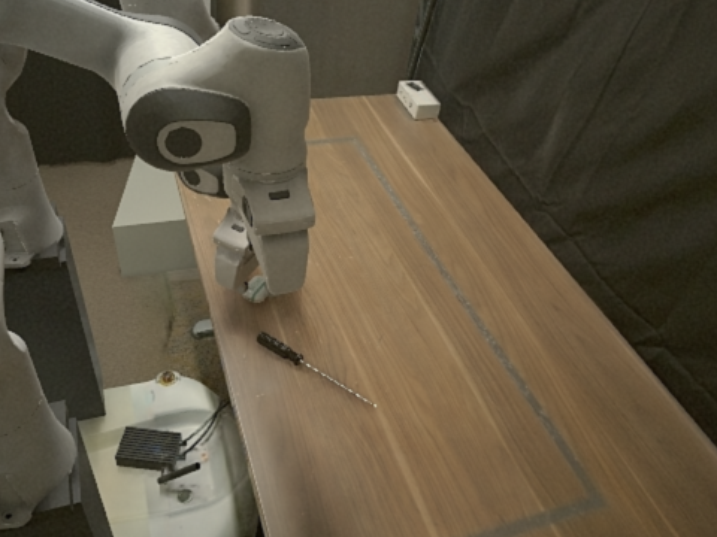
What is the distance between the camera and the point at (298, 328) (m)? 1.1 m
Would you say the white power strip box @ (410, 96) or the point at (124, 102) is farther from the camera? The white power strip box @ (410, 96)
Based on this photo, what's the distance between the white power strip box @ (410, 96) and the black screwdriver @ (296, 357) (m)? 1.0 m
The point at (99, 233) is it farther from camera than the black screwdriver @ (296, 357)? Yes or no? Yes
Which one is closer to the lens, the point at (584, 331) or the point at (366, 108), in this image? The point at (584, 331)
